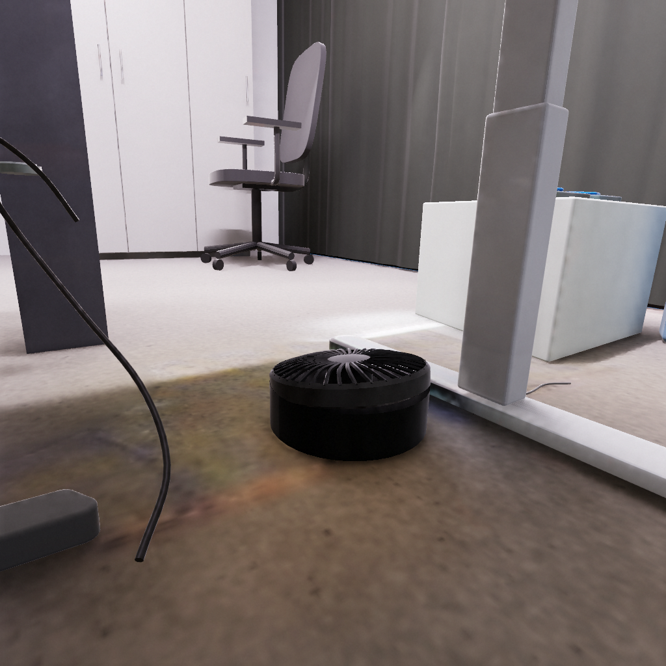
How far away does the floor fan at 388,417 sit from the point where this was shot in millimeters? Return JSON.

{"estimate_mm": 475}

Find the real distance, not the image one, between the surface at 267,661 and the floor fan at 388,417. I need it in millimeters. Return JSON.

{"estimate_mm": 259}

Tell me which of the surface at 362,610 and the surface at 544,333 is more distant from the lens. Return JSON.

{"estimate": "surface at 544,333"}

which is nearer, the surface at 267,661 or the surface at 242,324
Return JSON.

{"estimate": "surface at 267,661"}

